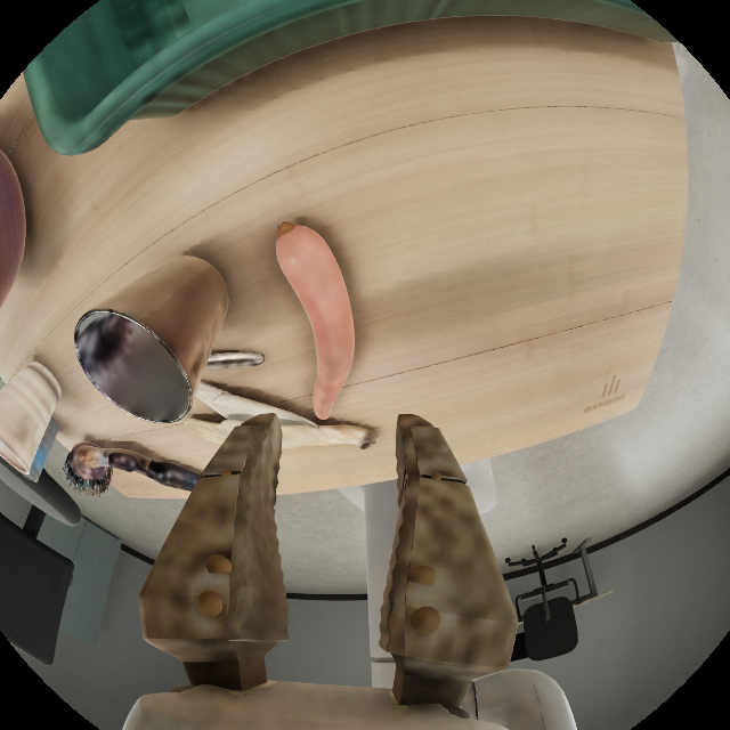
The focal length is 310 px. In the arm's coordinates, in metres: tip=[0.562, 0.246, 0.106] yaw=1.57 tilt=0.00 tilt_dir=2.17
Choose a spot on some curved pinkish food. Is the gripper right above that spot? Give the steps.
Curved pinkish food: at (329, 302)
Where the gripper would land: (346, 333)
Offset right in the image ≈ -0.008 m
Offset up in the image ≈ 0.022 m
Image right, in the arm's axes = (cos(yaw), sin(yaw)) = (cos(1.57), sin(1.57)) = (0.001, 1.000)
Image up, in the arm's axes = (-sin(yaw), cos(yaw)) = (-1.000, 0.001)
Move = offset right · image right + offset up · image up = -0.008 · (0.001, 1.000) + 0.022 · (-1.000, 0.001) = (-0.022, -0.008) m
New position = tip + move = (0.562, 0.246) + (-0.022, -0.008) = (0.540, 0.238) m
Distance to move = √((-0.022)² + (-0.008)²) = 0.023 m
Lined up (within 0.02 m)? 0.023 ≥ 0.02, so no
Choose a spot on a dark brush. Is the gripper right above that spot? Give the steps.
Dark brush: at (92, 468)
Where the gripper would land: (346, 333)
Offset right in the image ≈ -0.338 m
Offset up in the image ≈ -0.179 m
Image right, in the arm's axes = (cos(yaw), sin(yaw)) = (cos(1.57), sin(1.57)) = (0.001, 1.000)
Image up, in the arm's axes = (-sin(yaw), cos(yaw)) = (-1.000, 0.001)
Move = offset right · image right + offset up · image up = -0.338 · (0.001, 1.000) + (-0.179) · (-1.000, 0.001) = (0.179, -0.338) m
New position = tip + move = (0.562, 0.246) + (0.179, -0.338) = (0.741, -0.092) m
Distance to move = √(0.179² + (-0.338)²) = 0.382 m
Lined up (within 0.02 m)? 0.382 ≥ 0.02, so no
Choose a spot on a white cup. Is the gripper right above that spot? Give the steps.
White cup: at (30, 404)
Where the gripper would land: (346, 333)
Offset right in the image ≈ -0.328 m
Offset up in the image ≈ -0.048 m
Image right, in the arm's axes = (cos(yaw), sin(yaw)) = (cos(1.57), sin(1.57)) = (0.001, 1.000)
Image up, in the arm's axes = (-sin(yaw), cos(yaw)) = (-1.000, 0.001)
Move = offset right · image right + offset up · image up = -0.328 · (0.001, 1.000) + (-0.048) · (-1.000, 0.001) = (0.048, -0.328) m
New position = tip + move = (0.562, 0.246) + (0.048, -0.328) = (0.610, -0.082) m
Distance to move = √(0.048² + (-0.328)²) = 0.331 m
Lined up (within 0.02 m)? 0.331 ≥ 0.02, so no
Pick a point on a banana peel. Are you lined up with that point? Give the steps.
Banana peel: at (299, 435)
Where the gripper would land: (346, 333)
Offset right in the image ≈ -0.041 m
Offset up in the image ≈ -0.095 m
Image right, in the arm's axes = (cos(yaw), sin(yaw)) = (cos(1.57), sin(1.57)) = (0.001, 1.000)
Image up, in the arm's axes = (-sin(yaw), cos(yaw)) = (-1.000, 0.001)
Move = offset right · image right + offset up · image up = -0.041 · (0.001, 1.000) + (-0.095) · (-1.000, 0.001) = (0.095, -0.041) m
New position = tip + move = (0.562, 0.246) + (0.095, -0.041) = (0.657, 0.205) m
Distance to move = √(0.095² + (-0.041)²) = 0.103 m
Lined up (within 0.02 m)? 0.103 ≥ 0.02, so no
